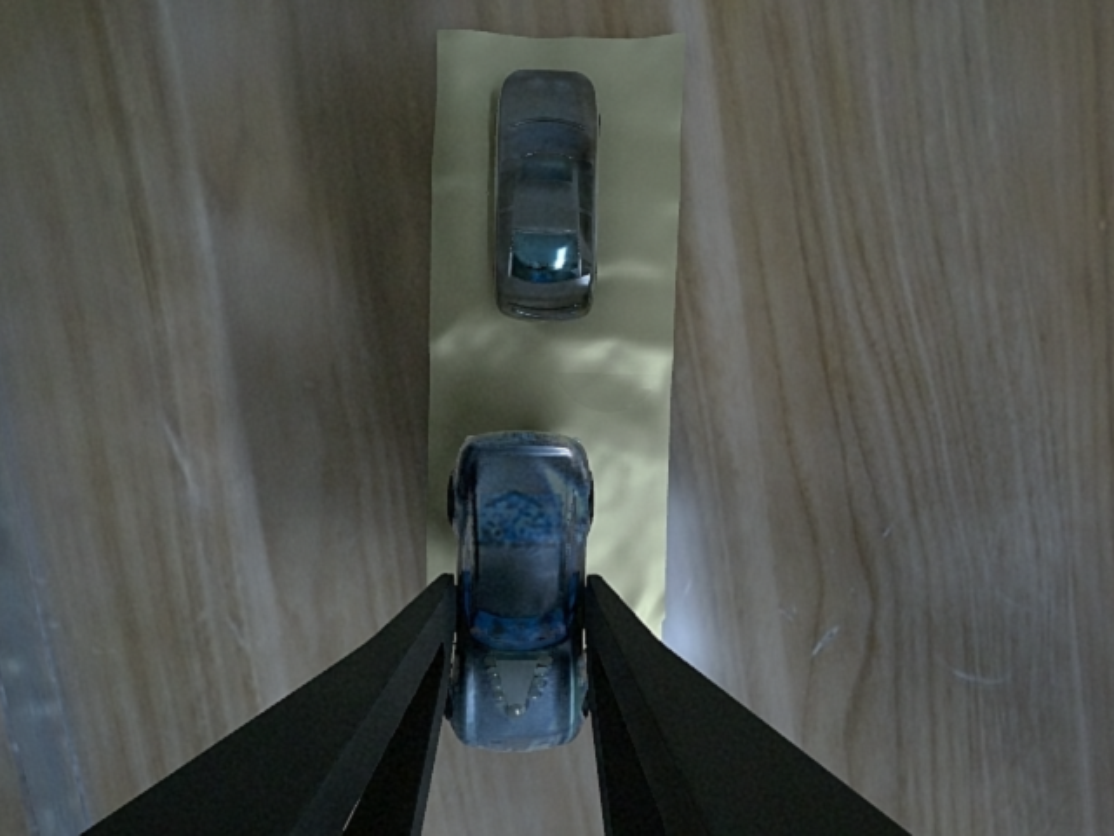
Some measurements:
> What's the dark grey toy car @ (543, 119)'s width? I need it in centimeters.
The estimated width of the dark grey toy car @ (543, 119) is 2.9 cm.
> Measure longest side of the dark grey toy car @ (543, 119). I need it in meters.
Along its longest axis, the dark grey toy car @ (543, 119) measures 0.071 m.
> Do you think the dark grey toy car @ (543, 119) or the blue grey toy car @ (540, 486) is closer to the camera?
Of the blue grey toy car @ (540, 486) and the dark grey toy car @ (543, 119), the one nearer the lens is the blue grey toy car.
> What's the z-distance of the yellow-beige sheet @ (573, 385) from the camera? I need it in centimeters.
From the lens, the yellow-beige sheet @ (573, 385) is about 15.6 cm away.
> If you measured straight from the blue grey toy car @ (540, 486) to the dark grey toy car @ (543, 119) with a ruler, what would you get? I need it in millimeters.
From the blue grey toy car @ (540, 486) to the dark grey toy car @ (543, 119) it is 105 mm.
